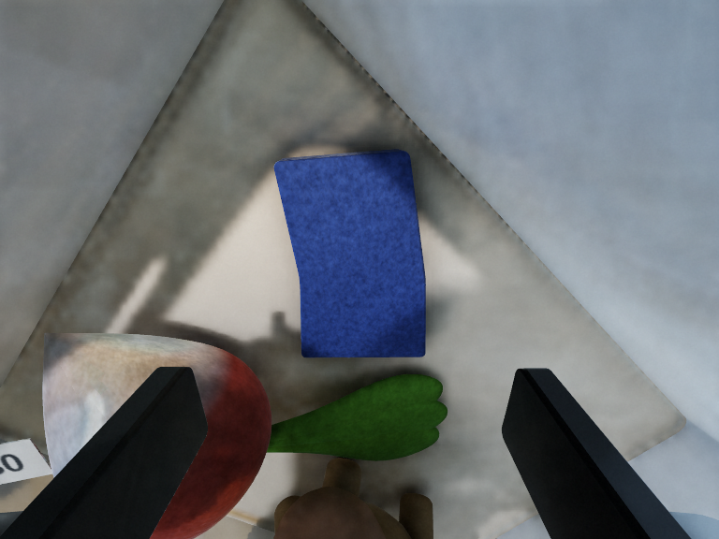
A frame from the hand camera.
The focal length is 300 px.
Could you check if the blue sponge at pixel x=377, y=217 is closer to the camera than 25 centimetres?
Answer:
Yes.
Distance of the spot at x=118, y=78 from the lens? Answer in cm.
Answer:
Around 8.1 centimetres.
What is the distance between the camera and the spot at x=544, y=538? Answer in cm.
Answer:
Around 23.2 centimetres.
